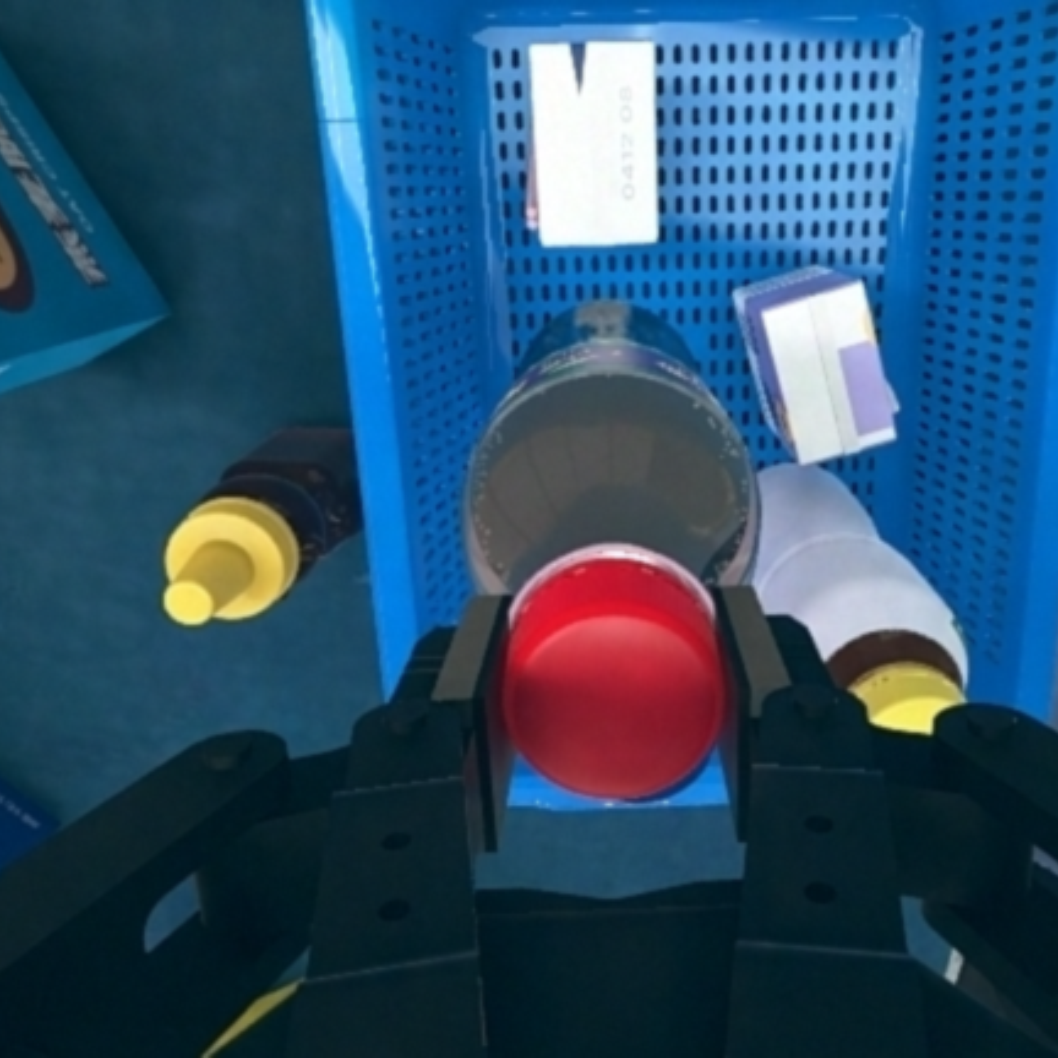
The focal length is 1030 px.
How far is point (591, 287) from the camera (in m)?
0.46
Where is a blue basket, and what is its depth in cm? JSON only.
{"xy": [1034, 522], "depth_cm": 39.1}
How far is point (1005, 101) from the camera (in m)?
0.38
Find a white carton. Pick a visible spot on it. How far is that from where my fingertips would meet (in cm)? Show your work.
Where the fingertips would meet: pixel (613, 664), depth ~ 15.6 cm
White carton: pixel (589, 123), depth ~ 33.8 cm
Ahead = object depth - fingertip depth = 33.8 - 15.6 = 18.2 cm
Right of the fingertips ~ -1.1 cm
Down from the fingertips ~ -15.4 cm
Distance = sqrt(ahead**2 + right**2 + down**2) = sqrt(18.2**2 + (-1.1)**2 + (-15.4)**2) = 23.9 cm
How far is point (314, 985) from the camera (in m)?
0.07
